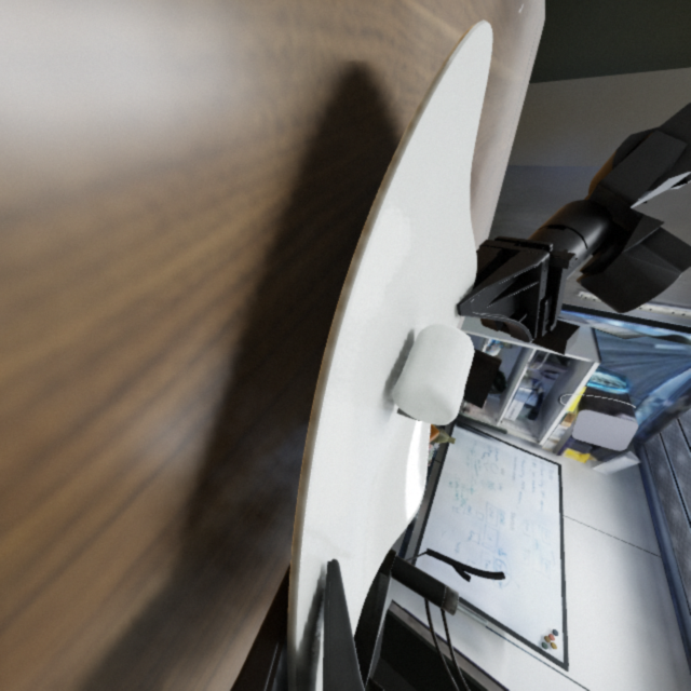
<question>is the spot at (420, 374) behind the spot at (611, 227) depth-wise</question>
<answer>No.</answer>
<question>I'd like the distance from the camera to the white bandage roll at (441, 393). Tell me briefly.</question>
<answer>Roughly 12.7 centimeters from the viewpoint.</answer>
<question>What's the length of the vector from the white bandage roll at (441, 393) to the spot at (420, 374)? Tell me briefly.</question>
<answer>About 1.3 centimeters.</answer>
